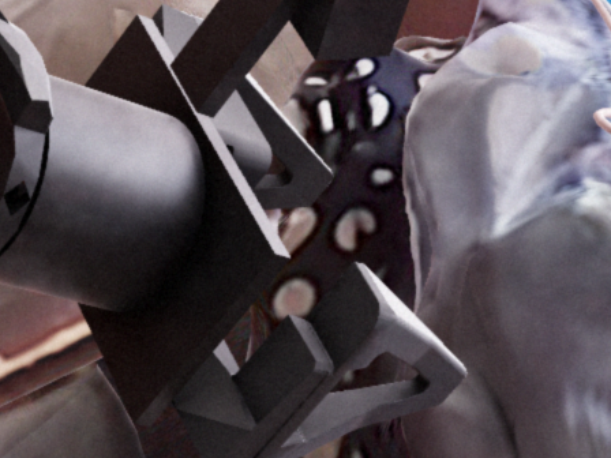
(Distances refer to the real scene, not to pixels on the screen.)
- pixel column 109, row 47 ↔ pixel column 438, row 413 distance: 63cm
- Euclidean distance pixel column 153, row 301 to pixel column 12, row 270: 5cm
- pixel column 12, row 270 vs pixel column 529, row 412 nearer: Pixel column 12, row 270
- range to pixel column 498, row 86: 103cm
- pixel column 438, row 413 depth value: 103cm
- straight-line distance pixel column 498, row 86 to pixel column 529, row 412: 17cm
